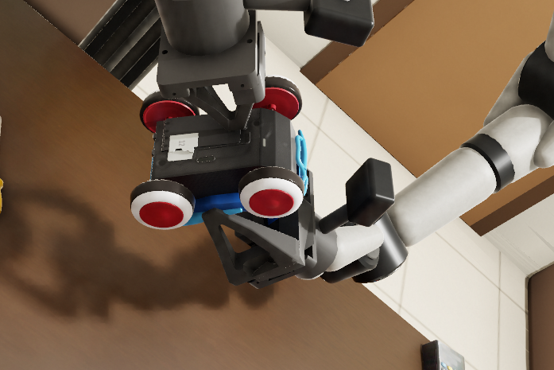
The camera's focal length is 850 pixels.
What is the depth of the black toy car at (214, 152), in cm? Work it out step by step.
True span: about 12.0 cm
Endpoints: (151, 155), (306, 148)
Span in the image = sqrt((306 - 151)^2 + (155 - 148)^2) = 155 px
Distance from the camera = focal length * true span / span in the image = 850 * 12.0 / 155 = 65.8 cm
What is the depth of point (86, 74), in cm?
92.5
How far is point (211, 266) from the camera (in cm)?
90.1
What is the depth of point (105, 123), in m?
0.905
